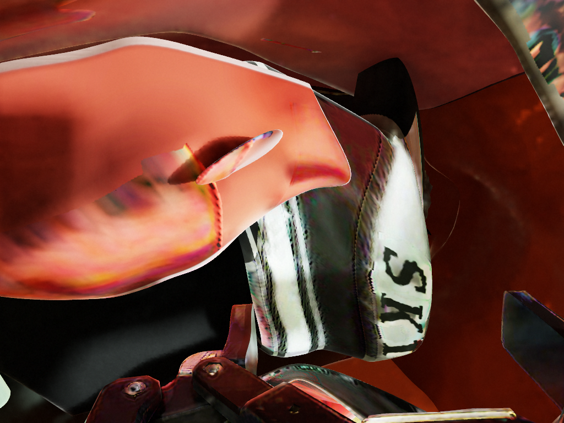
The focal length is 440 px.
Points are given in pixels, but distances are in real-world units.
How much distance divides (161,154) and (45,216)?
0.168 feet

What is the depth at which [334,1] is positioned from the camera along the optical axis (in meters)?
0.199

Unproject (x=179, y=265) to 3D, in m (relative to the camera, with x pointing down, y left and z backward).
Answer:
(0.025, 0.047, -0.203)

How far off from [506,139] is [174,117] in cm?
18.7

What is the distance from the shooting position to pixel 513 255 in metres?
0.264

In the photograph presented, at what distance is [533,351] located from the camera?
136mm

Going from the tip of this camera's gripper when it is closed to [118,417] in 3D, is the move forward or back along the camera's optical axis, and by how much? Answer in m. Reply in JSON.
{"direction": "back", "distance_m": 0.075}

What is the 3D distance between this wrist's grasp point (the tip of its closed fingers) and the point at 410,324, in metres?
0.049

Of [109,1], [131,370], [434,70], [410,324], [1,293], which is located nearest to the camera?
[109,1]

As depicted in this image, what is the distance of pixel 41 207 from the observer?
17.1 centimetres

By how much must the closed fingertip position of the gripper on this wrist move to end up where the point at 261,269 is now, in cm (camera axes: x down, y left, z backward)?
(-0.9, 4.4, -4.6)

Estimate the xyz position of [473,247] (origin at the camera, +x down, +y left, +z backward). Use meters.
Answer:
(0.025, -0.135, -0.312)

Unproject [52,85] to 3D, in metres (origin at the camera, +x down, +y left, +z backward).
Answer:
(-0.050, 0.091, -0.176)

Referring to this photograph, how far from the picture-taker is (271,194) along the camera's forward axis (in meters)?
0.196

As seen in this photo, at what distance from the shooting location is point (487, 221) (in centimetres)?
30.2

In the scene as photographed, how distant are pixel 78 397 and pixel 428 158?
0.896ft

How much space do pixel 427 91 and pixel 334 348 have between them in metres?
0.155

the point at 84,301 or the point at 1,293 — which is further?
the point at 84,301

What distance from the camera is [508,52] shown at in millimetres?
213

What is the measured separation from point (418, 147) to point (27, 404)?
0.940ft

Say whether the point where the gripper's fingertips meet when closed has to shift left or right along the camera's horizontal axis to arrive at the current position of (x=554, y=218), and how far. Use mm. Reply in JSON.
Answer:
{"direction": "right", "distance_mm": 106}

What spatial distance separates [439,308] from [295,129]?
17.4 centimetres

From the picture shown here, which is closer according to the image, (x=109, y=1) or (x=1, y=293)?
(x=109, y=1)

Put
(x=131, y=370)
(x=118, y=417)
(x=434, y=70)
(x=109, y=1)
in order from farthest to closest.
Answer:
(x=131, y=370) > (x=434, y=70) > (x=109, y=1) > (x=118, y=417)

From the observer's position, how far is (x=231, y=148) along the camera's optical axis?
7.17 inches

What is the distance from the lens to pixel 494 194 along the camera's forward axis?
0.289 m

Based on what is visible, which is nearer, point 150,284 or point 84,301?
point 150,284
